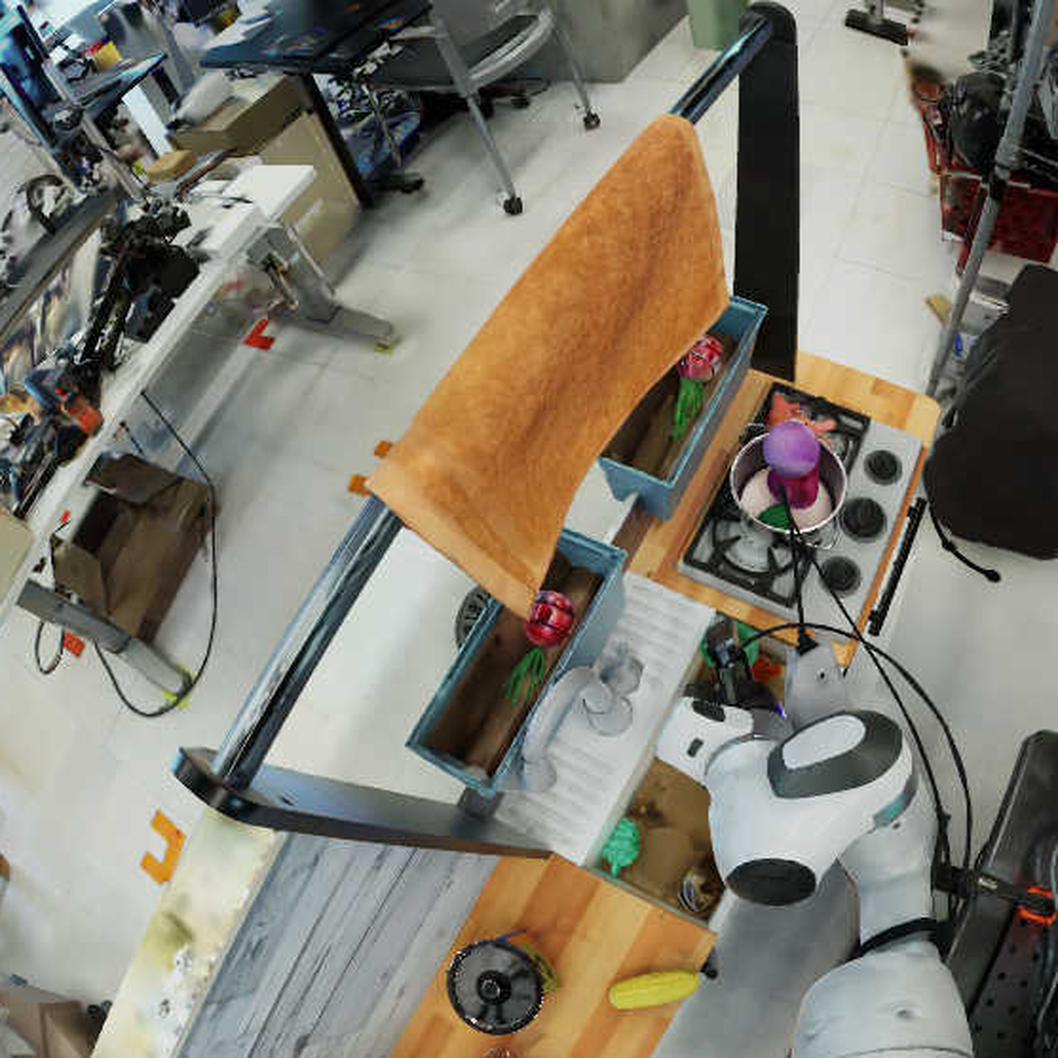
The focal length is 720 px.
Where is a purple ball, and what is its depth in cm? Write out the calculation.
Pixel: (794, 460)
Opposite edges: (771, 429), (810, 468)
Span in pixels = sqrt((810 - 771)**2 + (468 - 429)**2) = 55 px
True span ~ 6.0 cm
Distance = focal length * true span / span in pixels = 720 * 6.0 / 55 = 78.5 cm
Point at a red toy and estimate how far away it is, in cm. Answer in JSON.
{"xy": [542, 623], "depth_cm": 65.5}
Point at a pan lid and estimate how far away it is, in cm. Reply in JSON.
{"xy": [485, 973], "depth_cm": 59.7}
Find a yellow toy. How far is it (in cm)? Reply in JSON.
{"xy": [648, 994], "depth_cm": 61.5}
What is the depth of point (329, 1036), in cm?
49.3
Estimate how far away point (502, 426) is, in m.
0.353
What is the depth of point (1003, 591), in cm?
134.1
